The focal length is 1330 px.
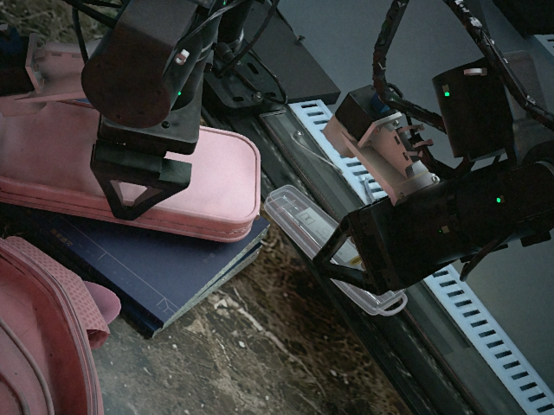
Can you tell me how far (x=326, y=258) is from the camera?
1.04 metres

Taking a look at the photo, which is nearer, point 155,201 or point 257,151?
point 155,201

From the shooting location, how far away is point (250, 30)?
124.9cm

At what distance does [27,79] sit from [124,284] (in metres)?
0.16

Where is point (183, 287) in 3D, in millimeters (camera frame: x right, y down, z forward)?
(-67, 58, 961)

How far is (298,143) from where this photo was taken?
1.16 meters

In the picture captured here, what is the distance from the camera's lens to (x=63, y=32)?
1160 millimetres

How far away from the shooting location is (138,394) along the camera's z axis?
905 mm

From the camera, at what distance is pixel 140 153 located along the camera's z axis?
2.931ft

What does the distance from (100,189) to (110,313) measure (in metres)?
0.09

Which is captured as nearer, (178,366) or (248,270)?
(178,366)

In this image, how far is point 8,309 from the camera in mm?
890

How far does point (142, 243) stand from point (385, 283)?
0.602 feet

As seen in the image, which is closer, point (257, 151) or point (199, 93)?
point (199, 93)

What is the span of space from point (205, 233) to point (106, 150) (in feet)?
0.39

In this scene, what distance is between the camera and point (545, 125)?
0.87 metres

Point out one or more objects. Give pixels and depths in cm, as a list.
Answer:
- clear plastic case (293,219): 106.4 cm
- dark blue book (153,328): 94.1 cm

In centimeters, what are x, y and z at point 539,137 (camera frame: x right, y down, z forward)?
(17.9, -4.8, 90.8)
